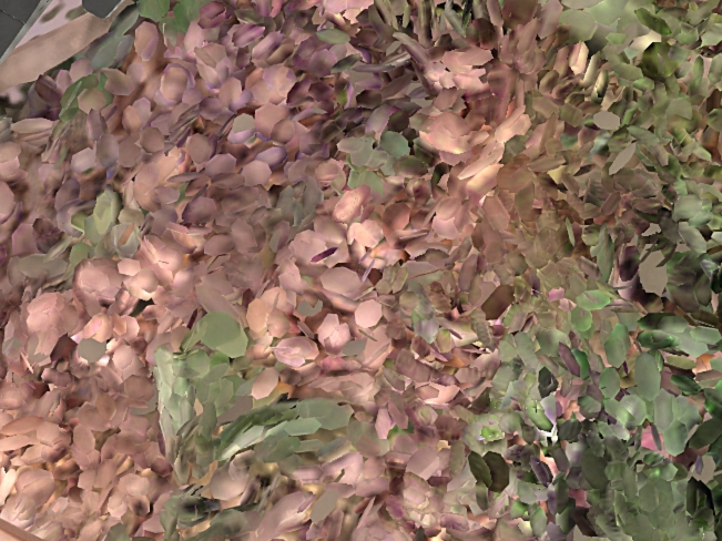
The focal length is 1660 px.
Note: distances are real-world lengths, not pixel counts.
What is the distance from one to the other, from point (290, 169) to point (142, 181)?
0.07m

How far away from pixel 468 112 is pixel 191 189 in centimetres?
16.0

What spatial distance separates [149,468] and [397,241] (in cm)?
14.1

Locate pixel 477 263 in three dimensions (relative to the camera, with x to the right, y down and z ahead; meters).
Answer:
(0.045, -0.003, 0.638)

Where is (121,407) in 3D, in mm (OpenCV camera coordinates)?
(-98, 56, 679)

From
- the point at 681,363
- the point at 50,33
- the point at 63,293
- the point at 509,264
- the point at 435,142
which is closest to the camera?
the point at 681,363

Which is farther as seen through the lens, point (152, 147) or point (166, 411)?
point (152, 147)

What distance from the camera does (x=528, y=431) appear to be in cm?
56.9

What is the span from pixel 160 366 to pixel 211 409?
26mm

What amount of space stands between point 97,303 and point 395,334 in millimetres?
198

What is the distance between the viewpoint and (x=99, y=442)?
715mm

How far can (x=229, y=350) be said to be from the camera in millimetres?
645

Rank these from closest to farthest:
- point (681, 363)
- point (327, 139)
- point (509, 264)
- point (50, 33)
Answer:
point (681, 363) → point (509, 264) → point (327, 139) → point (50, 33)

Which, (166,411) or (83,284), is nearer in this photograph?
(166,411)

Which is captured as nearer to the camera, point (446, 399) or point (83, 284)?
point (446, 399)

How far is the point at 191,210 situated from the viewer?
72.9 centimetres

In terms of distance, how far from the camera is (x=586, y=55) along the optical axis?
25.05 inches

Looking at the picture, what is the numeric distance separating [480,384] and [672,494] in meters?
0.12

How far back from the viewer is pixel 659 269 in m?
0.59

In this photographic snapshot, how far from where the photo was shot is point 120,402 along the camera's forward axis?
26.79 inches

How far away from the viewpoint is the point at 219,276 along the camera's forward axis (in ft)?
2.34

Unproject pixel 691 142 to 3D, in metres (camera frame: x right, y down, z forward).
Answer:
(0.121, -0.047, 0.607)

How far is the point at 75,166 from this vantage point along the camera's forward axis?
0.84 metres
